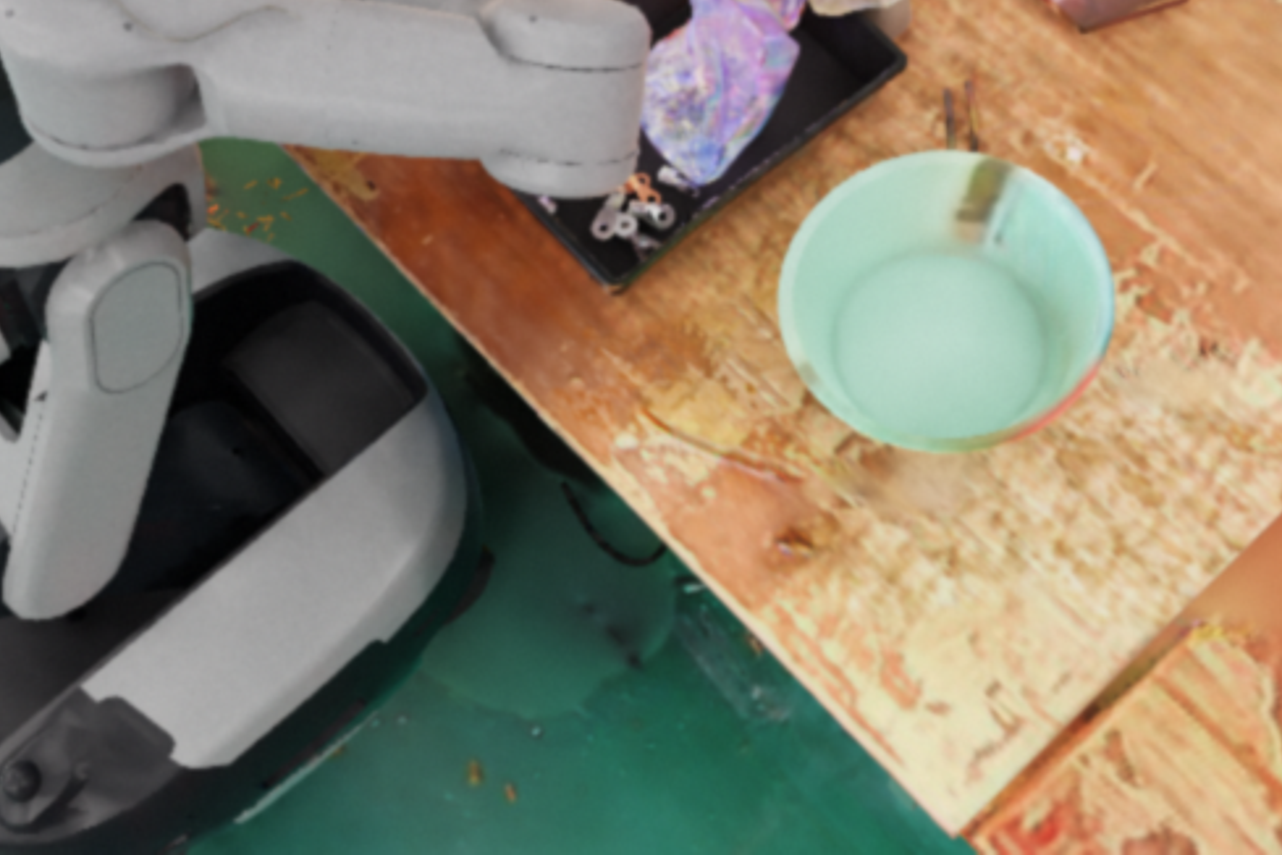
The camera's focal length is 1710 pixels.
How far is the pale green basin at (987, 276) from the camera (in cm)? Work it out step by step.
True size ≈ 27.4 cm
Edge pixels: (778, 301), (1113, 301)
Apparent size = 1113 - 778 = 335 px
Depth = focal length × true size / apparent size = 1710 × 27.4 / 335 = 139.9 cm
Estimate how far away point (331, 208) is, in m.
2.443
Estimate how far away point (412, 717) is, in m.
2.142
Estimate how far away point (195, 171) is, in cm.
148.8
